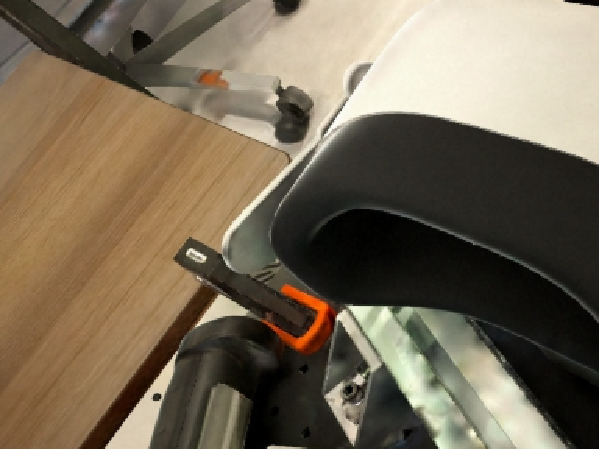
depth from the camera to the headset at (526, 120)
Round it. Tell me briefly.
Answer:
I'd say 28 cm.
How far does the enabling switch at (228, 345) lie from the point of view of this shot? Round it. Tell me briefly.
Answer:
Roughly 48 cm from the viewpoint.
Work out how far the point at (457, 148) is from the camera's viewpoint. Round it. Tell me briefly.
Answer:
Somewhere near 29 cm.
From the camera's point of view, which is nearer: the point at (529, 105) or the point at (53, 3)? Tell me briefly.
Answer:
The point at (529, 105) sits closer.
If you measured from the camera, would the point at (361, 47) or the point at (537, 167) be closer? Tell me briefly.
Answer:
Going with the point at (537, 167).
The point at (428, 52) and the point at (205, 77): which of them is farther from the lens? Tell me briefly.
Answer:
Looks like the point at (205, 77).
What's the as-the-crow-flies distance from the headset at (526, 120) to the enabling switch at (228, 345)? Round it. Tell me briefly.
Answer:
Best guess: 24 cm.
